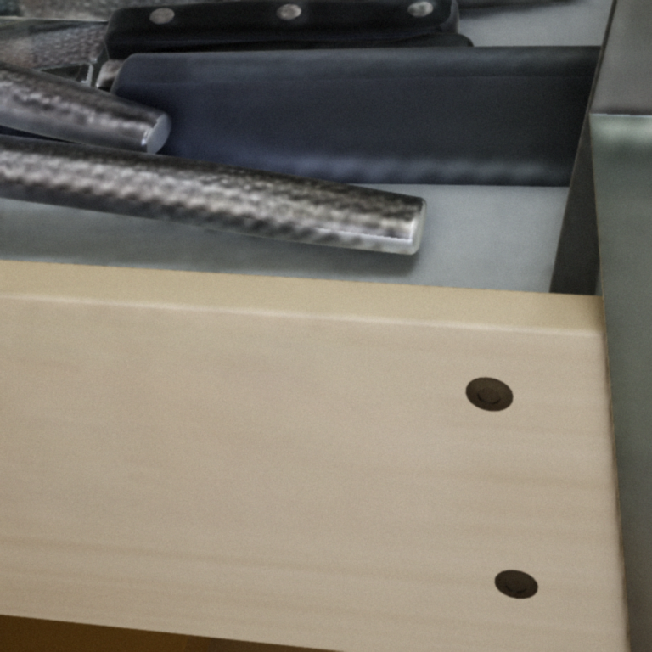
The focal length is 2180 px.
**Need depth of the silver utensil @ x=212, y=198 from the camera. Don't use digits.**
Five hundred eighty-one millimetres.

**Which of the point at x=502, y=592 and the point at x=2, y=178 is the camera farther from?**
The point at x=2, y=178.

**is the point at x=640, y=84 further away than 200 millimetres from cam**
Yes.

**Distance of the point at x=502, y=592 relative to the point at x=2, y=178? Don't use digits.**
One hundred ninety millimetres.

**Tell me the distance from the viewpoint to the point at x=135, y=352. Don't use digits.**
Four hundred sixty-nine millimetres.

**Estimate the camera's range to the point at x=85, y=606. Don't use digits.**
Five hundred forty-two millimetres.

